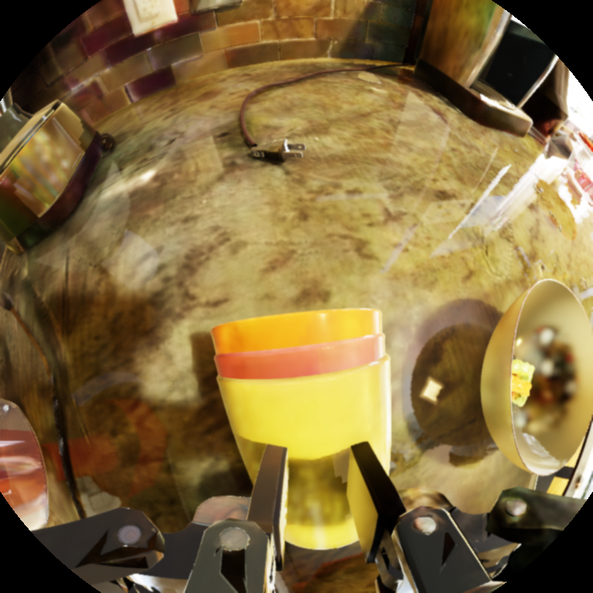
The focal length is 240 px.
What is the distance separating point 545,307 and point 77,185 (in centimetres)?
48.0

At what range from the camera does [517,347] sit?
0.435 ft

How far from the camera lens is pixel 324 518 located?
2.46 inches

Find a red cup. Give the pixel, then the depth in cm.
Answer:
[289, 366], 6.9 cm

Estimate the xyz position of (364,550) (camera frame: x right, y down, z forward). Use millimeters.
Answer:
(17, 63, 35)

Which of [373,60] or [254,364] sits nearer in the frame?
[254,364]

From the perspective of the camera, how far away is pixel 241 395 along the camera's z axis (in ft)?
0.241

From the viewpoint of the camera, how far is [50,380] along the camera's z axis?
13.0 cm

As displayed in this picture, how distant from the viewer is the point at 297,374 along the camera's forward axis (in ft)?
0.226

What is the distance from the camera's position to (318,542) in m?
0.062

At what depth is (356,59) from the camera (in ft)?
1.022

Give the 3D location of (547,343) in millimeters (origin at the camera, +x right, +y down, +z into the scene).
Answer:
(199, 38, 118)

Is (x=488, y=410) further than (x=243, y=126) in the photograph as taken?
No

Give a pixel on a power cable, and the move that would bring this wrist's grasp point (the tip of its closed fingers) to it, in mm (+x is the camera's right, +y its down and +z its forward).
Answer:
(273, 153), offset (-26, -183, 118)

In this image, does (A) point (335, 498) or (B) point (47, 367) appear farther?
(B) point (47, 367)

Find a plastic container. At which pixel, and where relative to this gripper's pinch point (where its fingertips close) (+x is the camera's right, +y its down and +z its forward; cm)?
(321,328), offset (0.1, -4.9, 0.3)

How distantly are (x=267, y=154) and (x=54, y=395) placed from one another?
0.292m

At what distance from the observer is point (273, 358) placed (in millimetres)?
70

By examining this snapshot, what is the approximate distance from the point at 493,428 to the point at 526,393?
0.062m

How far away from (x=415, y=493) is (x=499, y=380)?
8.4 centimetres
